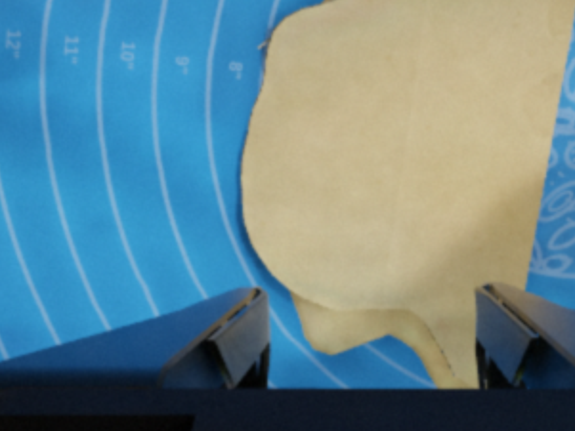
Could you tell me how far apart the spot at pixel (x=480, y=311) and the flattened dough sheet located at (x=449, y=103) really are in centimetres? Tell me briefly.
roughly 10.9 cm

Let me know the depth of the flattened dough sheet located at (x=449, y=103). Report lengths in centimetres. Tell me briefly.
Depth: 27.9 cm.

From the viewpoint of this shot, is the spot at pixel (x=350, y=309) under 20 cm away? Yes or no?
no

Looking at this photo, what's the depth of the spot at pixel (x=340, y=302) in centimetres? Answer in a sentence.
I'd estimate 29.4 cm.

